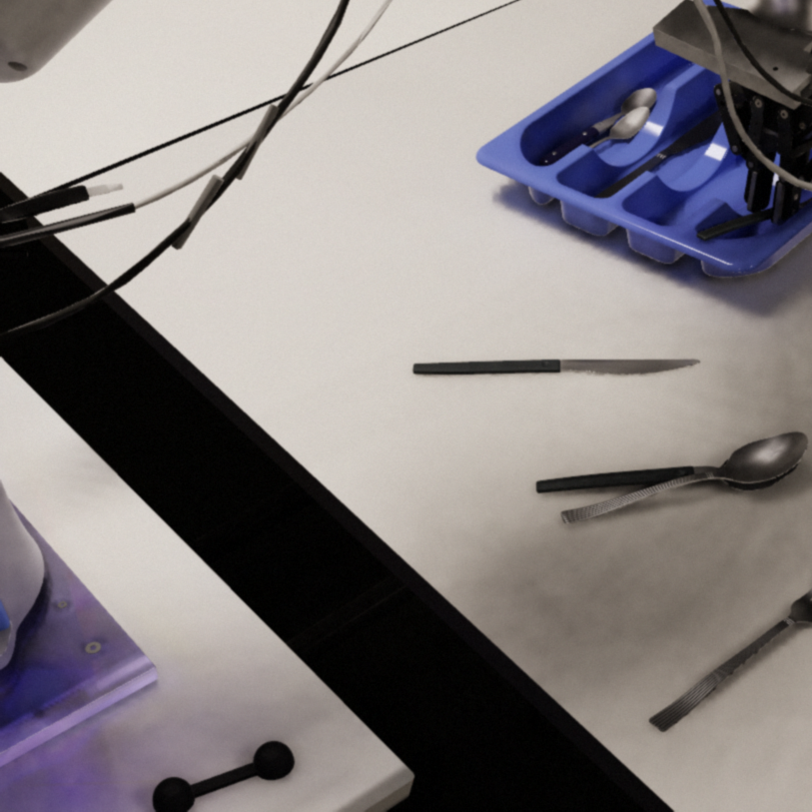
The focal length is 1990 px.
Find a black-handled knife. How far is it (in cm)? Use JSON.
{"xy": [491, 369], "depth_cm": 151.6}
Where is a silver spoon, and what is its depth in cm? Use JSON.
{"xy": [774, 462], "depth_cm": 140.6}
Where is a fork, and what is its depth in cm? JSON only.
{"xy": [808, 612], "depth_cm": 130.3}
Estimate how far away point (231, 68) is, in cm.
190.1
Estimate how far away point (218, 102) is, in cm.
185.1
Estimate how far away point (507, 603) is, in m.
1.32
